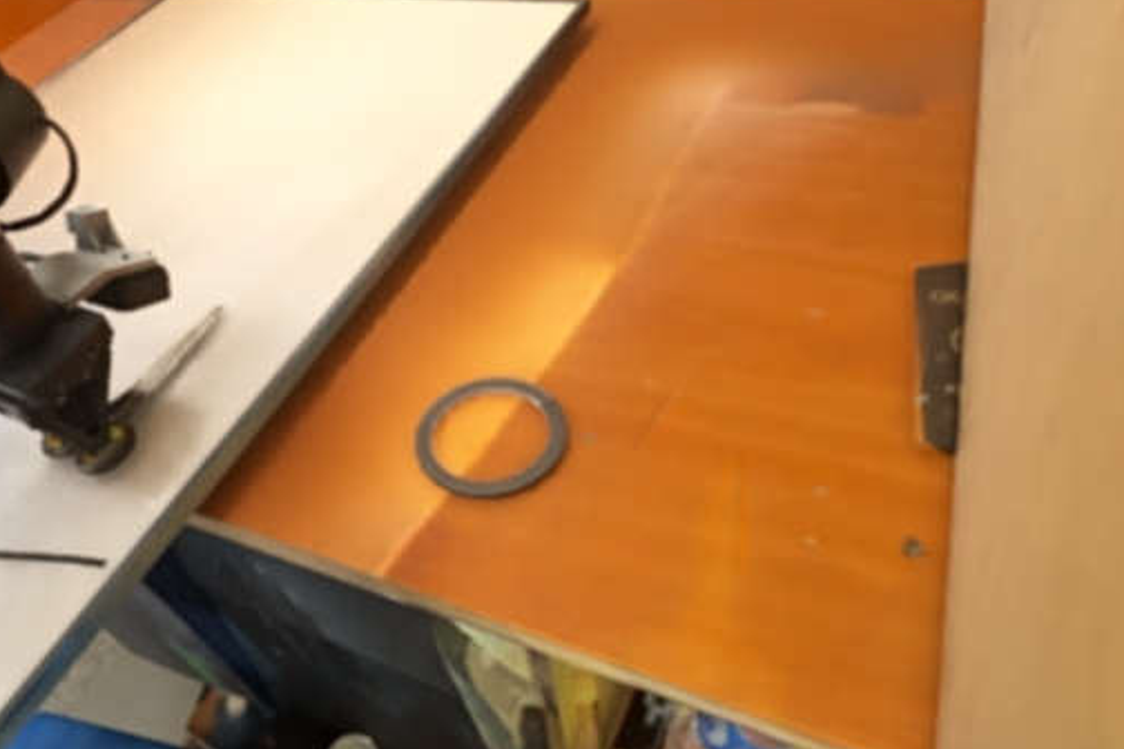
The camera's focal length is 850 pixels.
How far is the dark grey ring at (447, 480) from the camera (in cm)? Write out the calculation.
True span ≈ 9.8 cm
Edges: (414, 438), (568, 438)
Apparent span = 568 - 414 = 154 px
Depth = focal length × true span / apparent span = 850 × 9.8 / 154 = 54.1 cm
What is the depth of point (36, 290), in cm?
47.3
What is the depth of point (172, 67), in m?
0.948
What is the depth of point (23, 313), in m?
0.462
